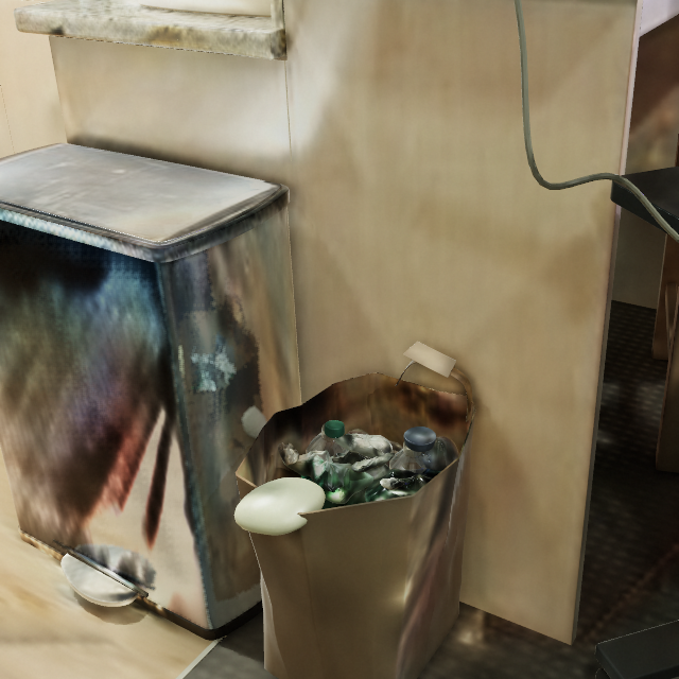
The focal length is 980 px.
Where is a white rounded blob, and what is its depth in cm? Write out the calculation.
Pixel: (273, 499)
Endpoints: (235, 521), (324, 492)
Span in pixels = √((324 - 235)² + (521 - 492)²) = 94 px
Real span ≈ 11.1 cm
Depth = focal length · real span / span in pixels = 980 · 11.1 / 94 = 115.7 cm
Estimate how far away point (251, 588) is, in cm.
150.0
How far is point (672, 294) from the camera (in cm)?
204.3
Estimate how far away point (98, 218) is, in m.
1.267
